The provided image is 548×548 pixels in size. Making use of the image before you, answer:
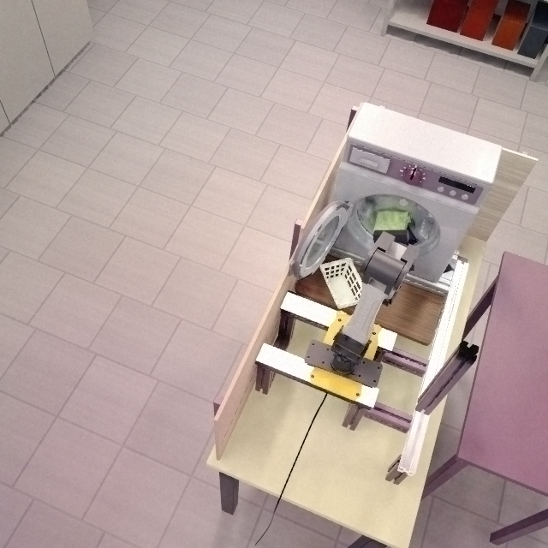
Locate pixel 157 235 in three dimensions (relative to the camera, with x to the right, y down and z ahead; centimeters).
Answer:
(-58.3, -19.4, 292.2)

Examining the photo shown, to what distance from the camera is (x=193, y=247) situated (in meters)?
2.897

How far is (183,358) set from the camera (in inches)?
101.43

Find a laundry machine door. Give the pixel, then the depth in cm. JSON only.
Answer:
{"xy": [306, 258], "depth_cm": 155.7}

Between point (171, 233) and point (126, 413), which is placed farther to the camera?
point (171, 233)

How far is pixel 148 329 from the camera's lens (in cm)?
264.1

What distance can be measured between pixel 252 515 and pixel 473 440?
966 millimetres

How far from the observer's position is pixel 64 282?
8.996 ft

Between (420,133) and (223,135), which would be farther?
(223,135)

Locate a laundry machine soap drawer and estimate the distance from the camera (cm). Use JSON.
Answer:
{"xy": [356, 158], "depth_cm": 152.0}

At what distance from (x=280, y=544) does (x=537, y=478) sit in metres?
1.002

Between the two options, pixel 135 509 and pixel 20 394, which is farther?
pixel 20 394

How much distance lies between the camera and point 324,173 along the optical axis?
321.4 cm

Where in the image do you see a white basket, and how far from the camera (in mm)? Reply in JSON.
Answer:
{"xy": [338, 290], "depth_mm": 1792}

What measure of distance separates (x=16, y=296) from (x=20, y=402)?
516mm

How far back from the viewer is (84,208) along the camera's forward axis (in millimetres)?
2982

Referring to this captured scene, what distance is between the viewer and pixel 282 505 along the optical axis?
2.273m

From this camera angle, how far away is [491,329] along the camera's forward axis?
190.5 cm

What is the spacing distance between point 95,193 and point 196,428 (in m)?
1.370

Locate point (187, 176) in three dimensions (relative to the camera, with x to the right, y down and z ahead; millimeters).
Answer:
(-461, -521, 3139)
